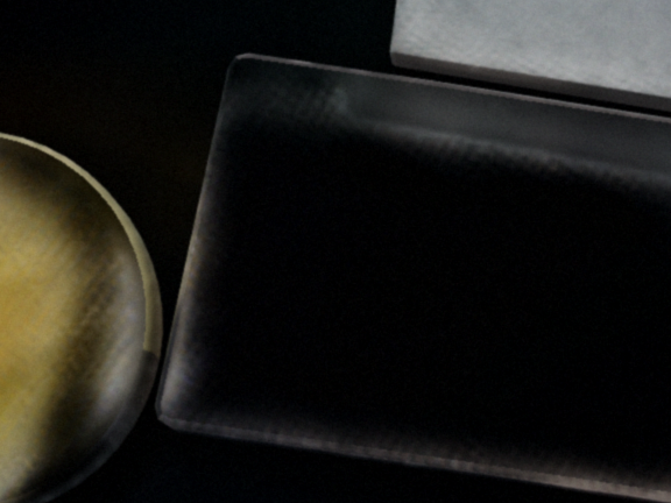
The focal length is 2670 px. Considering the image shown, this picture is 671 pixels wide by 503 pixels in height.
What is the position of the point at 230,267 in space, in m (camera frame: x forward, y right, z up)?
(0.553, -0.022, -0.003)

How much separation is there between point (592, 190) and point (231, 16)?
91 millimetres

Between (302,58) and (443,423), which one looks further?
(302,58)

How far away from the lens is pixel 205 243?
55.4cm

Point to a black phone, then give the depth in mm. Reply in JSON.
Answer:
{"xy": [511, 362], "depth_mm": 545}

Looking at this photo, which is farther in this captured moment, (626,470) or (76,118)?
(76,118)

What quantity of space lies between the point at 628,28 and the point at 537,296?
6.2 cm

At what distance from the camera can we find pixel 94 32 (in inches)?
23.00

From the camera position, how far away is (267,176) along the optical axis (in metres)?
0.555

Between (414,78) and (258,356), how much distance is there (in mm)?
67

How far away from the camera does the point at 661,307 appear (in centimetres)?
54.5

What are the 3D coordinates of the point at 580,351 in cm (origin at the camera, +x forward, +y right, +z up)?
(54.5, 5.0, -2.0)

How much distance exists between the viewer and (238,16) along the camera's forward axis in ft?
1.911

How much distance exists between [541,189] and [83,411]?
0.105 meters

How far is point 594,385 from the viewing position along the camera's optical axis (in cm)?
54.3

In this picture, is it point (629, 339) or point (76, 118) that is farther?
point (76, 118)

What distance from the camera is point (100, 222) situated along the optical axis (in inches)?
21.88

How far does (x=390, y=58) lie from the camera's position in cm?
57.8
